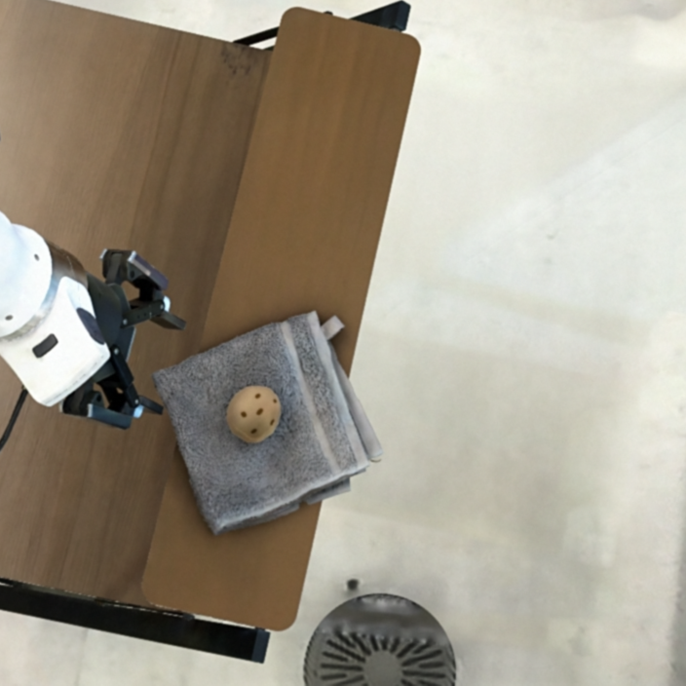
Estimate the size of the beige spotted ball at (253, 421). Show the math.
True size ≈ 5.3 cm
Endpoints: (253, 385), (253, 442)
Size in the image = 442 - 385 = 57 px
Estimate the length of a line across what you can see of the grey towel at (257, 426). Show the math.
True size ≈ 18.1 cm
Endpoints: (181, 454), (354, 391)
Size in the image = sqrt((354 - 181)^2 + (454 - 391)^2) = 184 px
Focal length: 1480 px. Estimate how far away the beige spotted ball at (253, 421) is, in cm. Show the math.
Distance = focal length * true size / size in the image = 1480 * 5.3 / 57 = 137.6 cm
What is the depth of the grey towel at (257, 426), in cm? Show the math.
Distance = focal length * true size / size in the image = 1480 * 18.1 / 184 = 145.6 cm
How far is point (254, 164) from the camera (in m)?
1.499
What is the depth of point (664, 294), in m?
2.399
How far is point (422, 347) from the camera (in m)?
2.338
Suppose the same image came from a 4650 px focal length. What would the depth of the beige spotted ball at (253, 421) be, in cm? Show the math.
Distance = focal length * true size / size in the image = 4650 * 5.3 / 57 = 432.4 cm
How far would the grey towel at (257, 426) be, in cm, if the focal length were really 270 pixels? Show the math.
Distance = focal length * true size / size in the image = 270 * 18.1 / 184 = 26.6 cm
